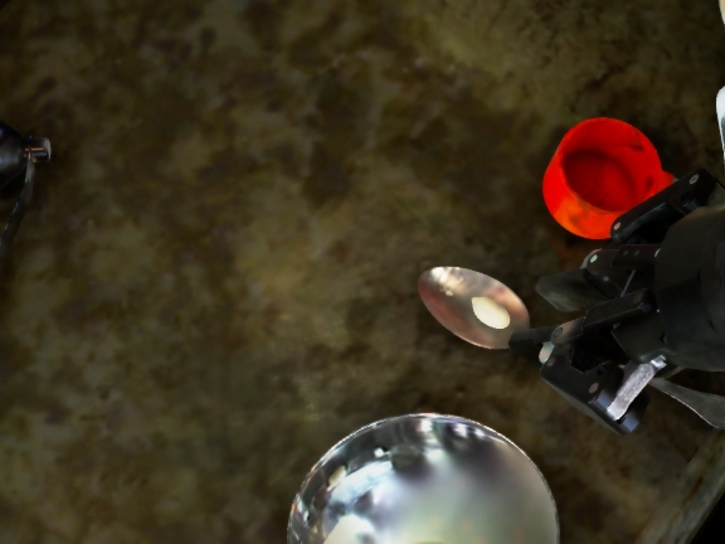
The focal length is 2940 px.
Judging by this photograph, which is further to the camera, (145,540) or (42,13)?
(42,13)

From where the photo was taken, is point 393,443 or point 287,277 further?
point 287,277

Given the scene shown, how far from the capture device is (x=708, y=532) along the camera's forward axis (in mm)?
1559

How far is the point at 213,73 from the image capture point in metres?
1.519

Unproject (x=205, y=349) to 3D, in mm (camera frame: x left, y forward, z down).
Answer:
(77, 1443, 38)

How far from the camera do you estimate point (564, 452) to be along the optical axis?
55.33 inches

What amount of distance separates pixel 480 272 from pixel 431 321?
3.6cm

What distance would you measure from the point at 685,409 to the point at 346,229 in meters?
0.194

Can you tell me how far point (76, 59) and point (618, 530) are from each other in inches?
15.12

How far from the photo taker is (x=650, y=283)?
4.367 feet

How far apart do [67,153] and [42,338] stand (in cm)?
10.6

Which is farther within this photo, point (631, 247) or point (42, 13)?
point (42, 13)

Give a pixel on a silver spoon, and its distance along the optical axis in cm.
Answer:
(460, 319), 143.6 cm

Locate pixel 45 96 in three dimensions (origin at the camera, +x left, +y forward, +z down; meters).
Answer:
(0.163, 1.519, -0.091)

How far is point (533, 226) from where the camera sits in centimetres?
146.5

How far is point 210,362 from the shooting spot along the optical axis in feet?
4.724

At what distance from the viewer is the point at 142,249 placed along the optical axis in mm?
1472

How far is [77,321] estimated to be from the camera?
1455 mm
